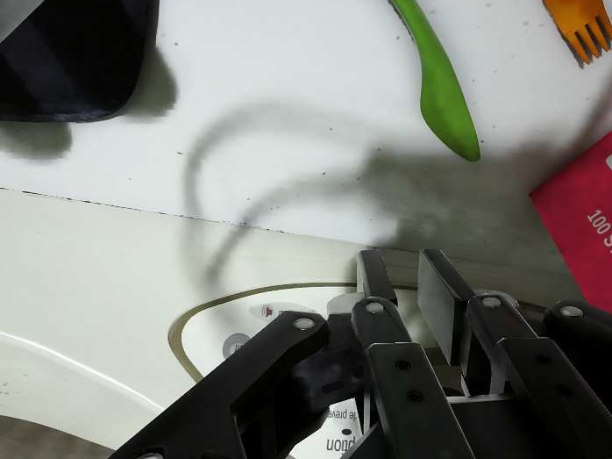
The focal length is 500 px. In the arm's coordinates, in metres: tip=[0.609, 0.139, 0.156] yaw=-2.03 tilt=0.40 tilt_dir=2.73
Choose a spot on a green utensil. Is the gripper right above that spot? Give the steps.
Green utensil: pixel (449, 115)
Where the gripper would land: (353, 84)
Offset right in the picture ≈ 0.055 m
Offset up in the picture ≈ -0.016 m
Picture right, in the arm's axes = (cos(yaw), sin(yaw)) = (cos(-2.03), sin(-2.03)) = (-0.443, -0.896)
Picture up, in the arm's axes = (-sin(yaw), cos(yaw)) = (0.896, -0.443)
Move = offset right × picture right + offset up × picture up = 0.055 × (-0.443, -0.896) + (-0.016) × (0.896, -0.443) = (-0.039, -0.042) m
Goal = tip + move = (0.609, 0.139) + (-0.039, -0.042) = (0.570, 0.097) m
Length of the move = √((-0.039)² + (-0.042)²) = 0.057 m
Lined up (within 0.02 m)? 0.057 ≥ 0.02, so no
